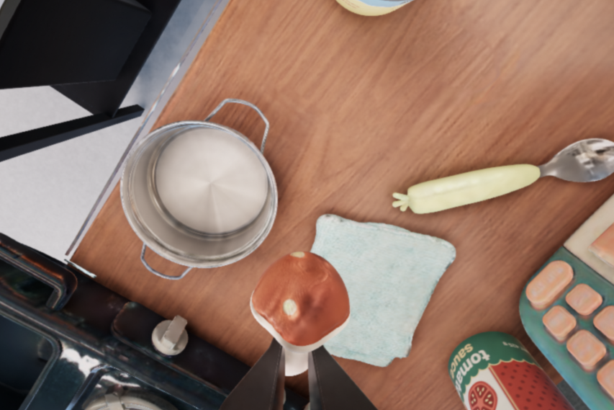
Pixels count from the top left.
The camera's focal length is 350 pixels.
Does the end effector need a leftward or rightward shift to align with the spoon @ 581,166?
right
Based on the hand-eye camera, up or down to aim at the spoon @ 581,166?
up
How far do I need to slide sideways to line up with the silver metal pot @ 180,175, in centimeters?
8.3 centimeters left
